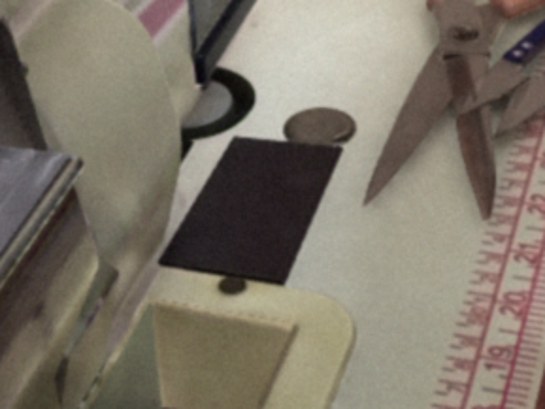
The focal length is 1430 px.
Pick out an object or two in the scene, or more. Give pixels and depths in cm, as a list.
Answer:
- pink-handled scissors (457, 42): 54.2 cm
- round metal disc (302, 129): 51.1 cm

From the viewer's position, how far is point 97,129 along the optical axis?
0.40 meters

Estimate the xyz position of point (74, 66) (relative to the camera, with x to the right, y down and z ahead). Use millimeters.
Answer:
(-55, -38, 393)

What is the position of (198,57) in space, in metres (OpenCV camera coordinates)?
(-0.027, -0.055, 0.532)

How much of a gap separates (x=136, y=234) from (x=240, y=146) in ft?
0.30

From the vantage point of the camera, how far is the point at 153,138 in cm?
42.5

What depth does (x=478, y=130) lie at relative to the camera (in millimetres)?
498

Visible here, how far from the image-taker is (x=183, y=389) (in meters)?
0.46

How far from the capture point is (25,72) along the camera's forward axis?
0.36 meters

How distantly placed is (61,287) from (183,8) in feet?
0.68

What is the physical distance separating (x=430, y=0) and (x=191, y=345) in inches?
7.69

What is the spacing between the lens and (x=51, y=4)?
38.9 centimetres

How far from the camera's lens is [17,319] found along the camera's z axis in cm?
30.8

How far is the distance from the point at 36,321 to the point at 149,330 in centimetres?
13.1

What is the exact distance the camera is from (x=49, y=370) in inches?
13.87
